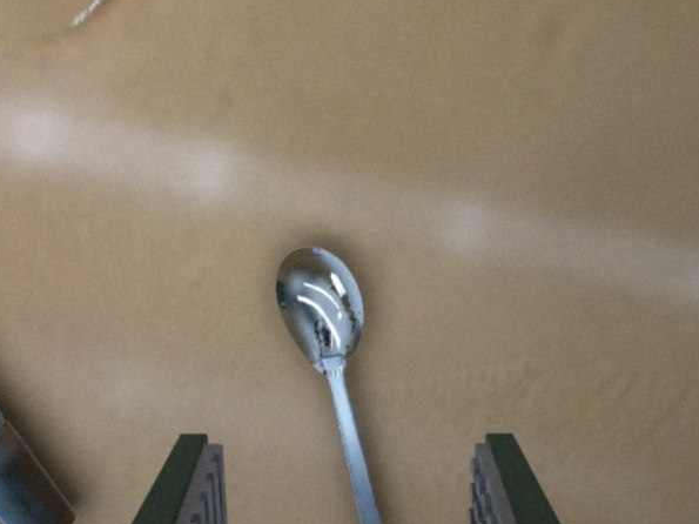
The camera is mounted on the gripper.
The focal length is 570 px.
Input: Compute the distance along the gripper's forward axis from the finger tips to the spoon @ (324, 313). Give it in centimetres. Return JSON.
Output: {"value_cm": 8.6}
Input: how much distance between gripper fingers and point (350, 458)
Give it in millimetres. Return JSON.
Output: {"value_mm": 100}
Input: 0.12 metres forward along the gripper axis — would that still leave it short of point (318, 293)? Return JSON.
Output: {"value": false}
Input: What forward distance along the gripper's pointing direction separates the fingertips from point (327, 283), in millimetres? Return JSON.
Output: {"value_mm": 85}
